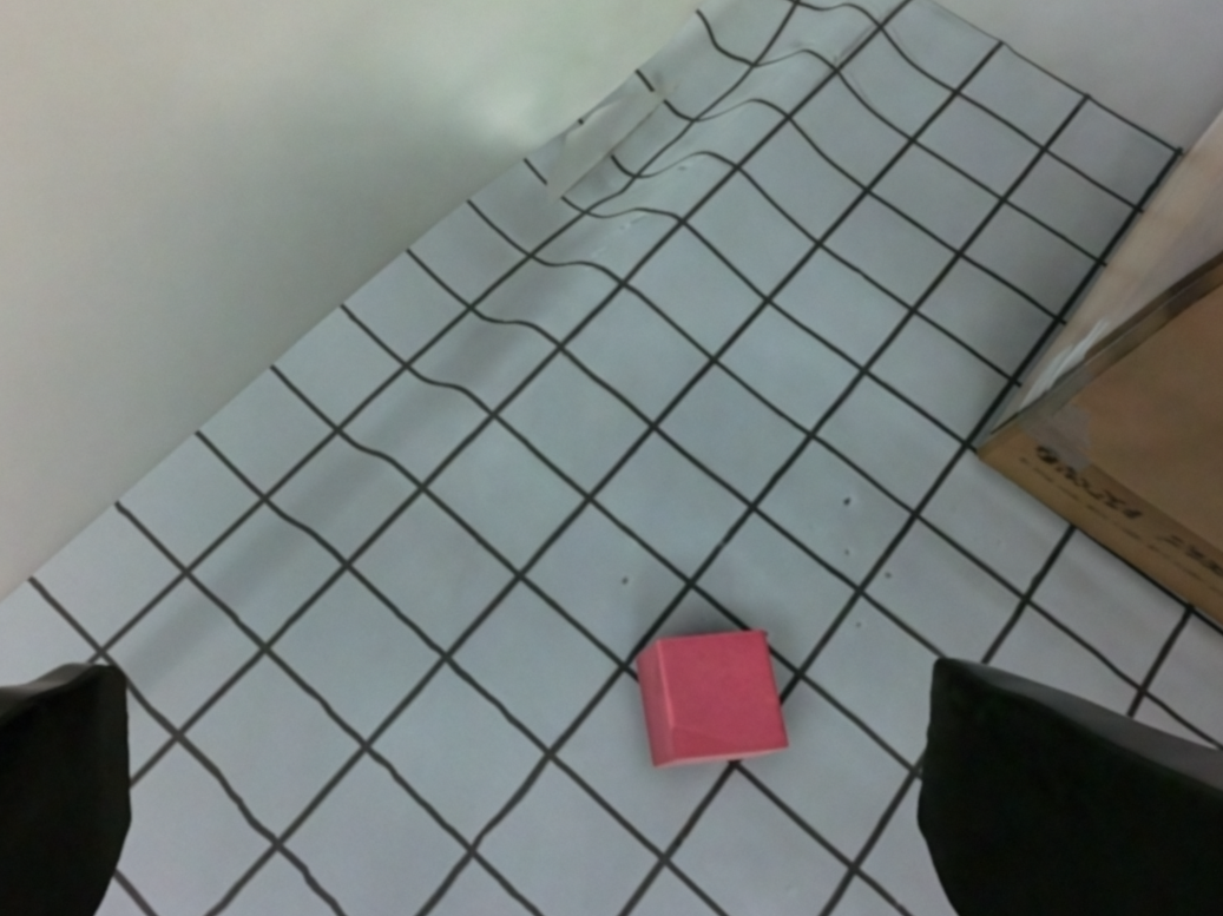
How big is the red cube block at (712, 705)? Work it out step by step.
True span ≈ 3.8 cm
Opposite edges: (701, 635), (721, 760)
Apparent span = √((721 - 701)² + (760 - 635)²) = 127 px
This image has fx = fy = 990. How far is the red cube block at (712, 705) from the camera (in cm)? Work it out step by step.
Distance from the camera = focal length × true span / apparent span = 990 × 3.8 / 127 = 29.6 cm
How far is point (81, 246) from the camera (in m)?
0.427
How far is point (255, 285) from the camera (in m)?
0.424
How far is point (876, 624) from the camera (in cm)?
35.3
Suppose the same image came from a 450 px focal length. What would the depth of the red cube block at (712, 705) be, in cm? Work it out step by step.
Distance from the camera = focal length × true span / apparent span = 450 × 3.8 / 127 = 13.5 cm
